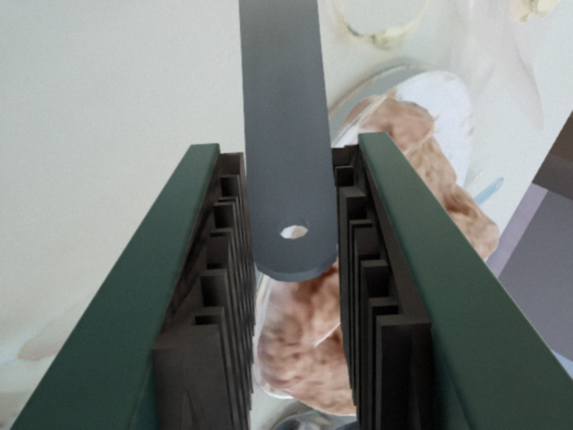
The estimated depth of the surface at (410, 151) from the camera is 30.6 cm.
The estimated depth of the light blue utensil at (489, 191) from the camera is 48.4 cm.
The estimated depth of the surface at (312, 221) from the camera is 8.5 cm.
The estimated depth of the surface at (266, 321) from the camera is 30.6 cm.
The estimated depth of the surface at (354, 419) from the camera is 47.5 cm.
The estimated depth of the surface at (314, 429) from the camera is 42.4 cm.
